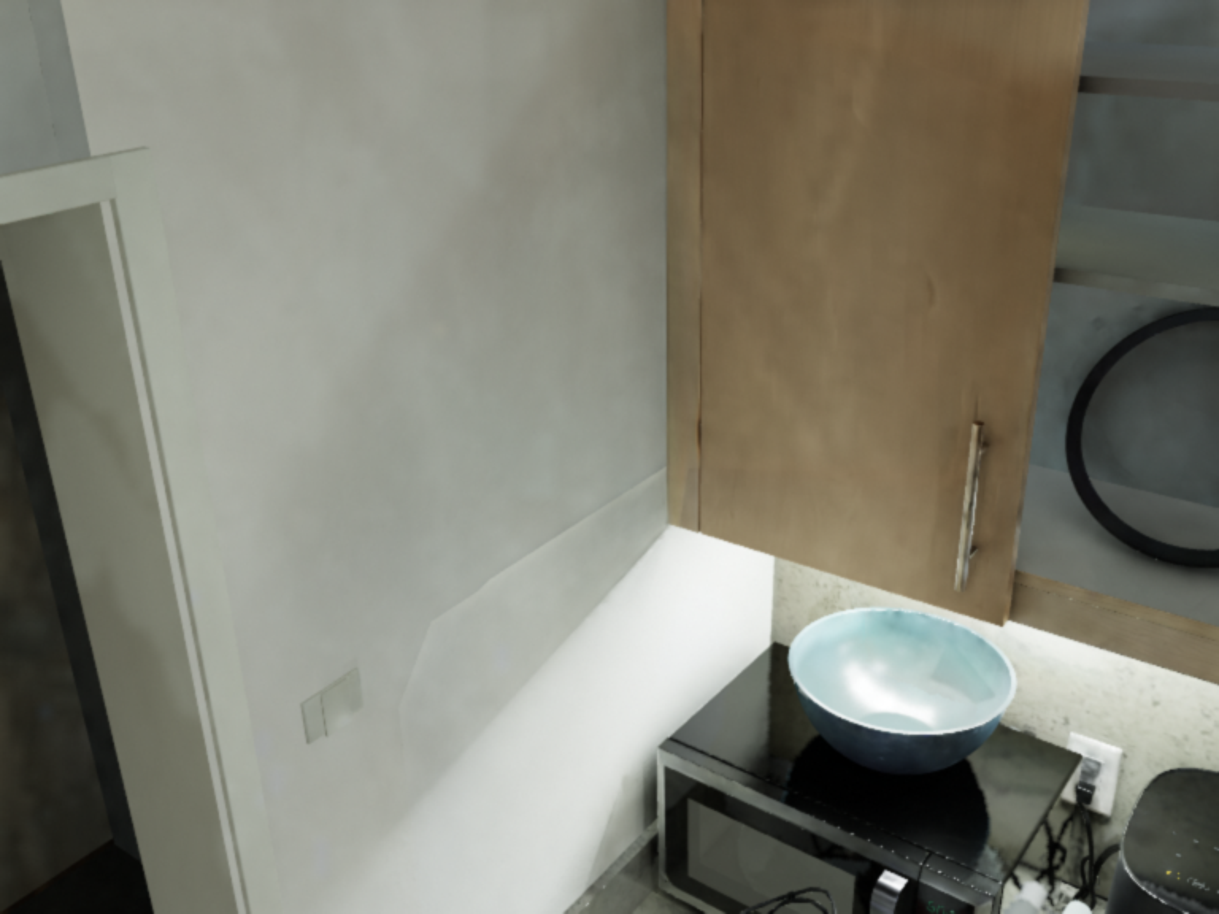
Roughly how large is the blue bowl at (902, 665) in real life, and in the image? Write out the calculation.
Physical span ≈ 28.7 cm
Edges: (796, 691), (1015, 691)
Apparent span = 1015 - 796 = 219 px
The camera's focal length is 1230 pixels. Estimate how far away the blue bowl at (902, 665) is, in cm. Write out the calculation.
Depth = focal length × physical span / apparent span = 1230 × 28.7 / 219 = 161.2 cm
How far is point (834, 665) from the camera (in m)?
1.75
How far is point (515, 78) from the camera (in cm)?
118.5
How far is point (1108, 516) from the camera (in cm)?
141.0
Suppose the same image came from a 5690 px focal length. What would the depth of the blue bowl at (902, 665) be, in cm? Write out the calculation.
Depth = focal length × physical span / apparent span = 5690 × 28.7 / 219 = 745.7 cm
